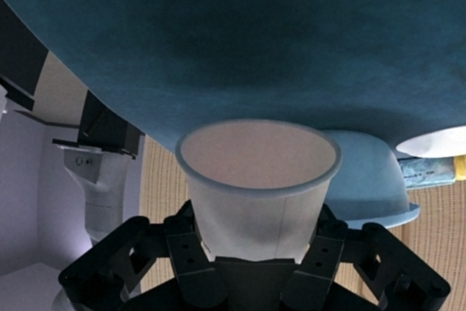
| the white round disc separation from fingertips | 25.9 centimetres |
